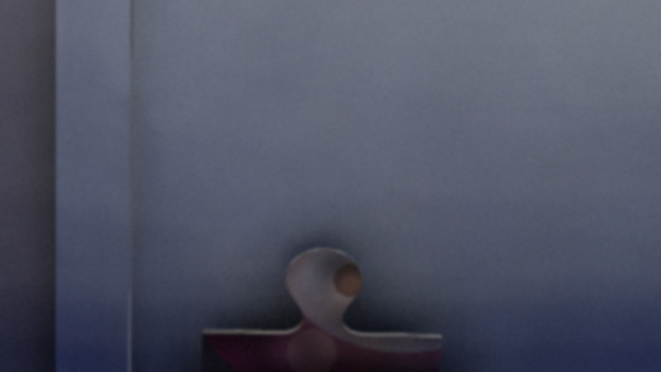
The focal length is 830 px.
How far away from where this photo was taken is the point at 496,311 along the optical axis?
11.6cm

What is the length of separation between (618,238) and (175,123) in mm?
63

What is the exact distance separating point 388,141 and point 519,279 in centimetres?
2.6

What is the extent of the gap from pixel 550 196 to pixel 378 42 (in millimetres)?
32

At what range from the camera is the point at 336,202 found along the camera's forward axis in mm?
114

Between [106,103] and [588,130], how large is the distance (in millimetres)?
65

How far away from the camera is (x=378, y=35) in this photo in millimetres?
113

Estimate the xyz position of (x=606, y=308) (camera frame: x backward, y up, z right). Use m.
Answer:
(-0.117, -0.017, 0.038)

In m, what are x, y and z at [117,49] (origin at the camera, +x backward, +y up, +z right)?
(-0.110, 0.018, -0.028)

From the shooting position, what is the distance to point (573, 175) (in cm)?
11.5

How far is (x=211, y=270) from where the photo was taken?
11.4 cm

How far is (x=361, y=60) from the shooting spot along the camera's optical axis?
4.45 inches

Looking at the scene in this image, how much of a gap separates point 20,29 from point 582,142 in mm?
79

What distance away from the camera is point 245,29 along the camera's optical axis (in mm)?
112

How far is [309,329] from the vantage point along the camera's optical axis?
10.2cm

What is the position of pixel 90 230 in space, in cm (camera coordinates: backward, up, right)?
(-11.1, -0.6, -3.2)

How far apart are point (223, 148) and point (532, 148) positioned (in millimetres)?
42

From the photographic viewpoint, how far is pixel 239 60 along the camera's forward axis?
11.2cm
